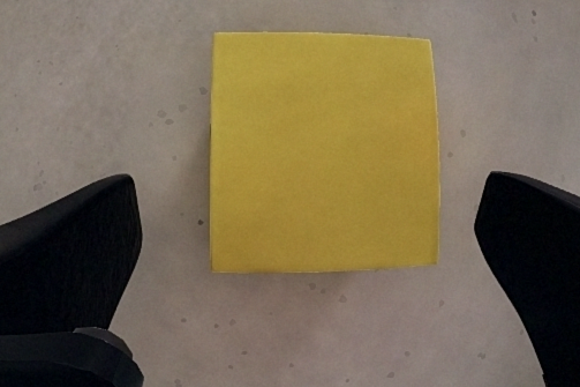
Projected onto the approach axis, the distance from the fingertips to the spot at (397, 362) comes to 14 millimetres.
Projected onto the approach axis, the distance from the fingertips to the spot at (386, 385) comes to 9 millimetres.
Projected onto the approach axis, the distance from the fingertips to the spot at (318, 0) comes to 85 millimetres.
